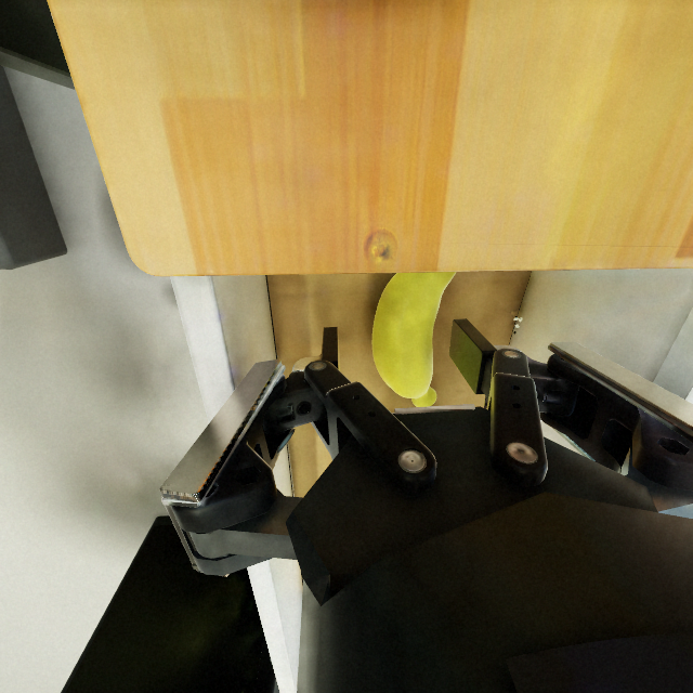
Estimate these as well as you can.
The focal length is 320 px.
The nearer to the camera, of point (153, 590) and the yellow toy food at (393, 362), is the yellow toy food at (393, 362).
The z-distance from the camera to point (610, 78) is 2.5in.
Between point (265, 589) and point (671, 192), the greater distance from the camera belongs to point (265, 589).
The distance from the camera to point (266, 296) is 6.5in.
The Euclidean distance from point (265, 589) to the yellow toy food at (393, 362) measures 5.5in.
Point (64, 598) has a depth from the camera of 47.5in.
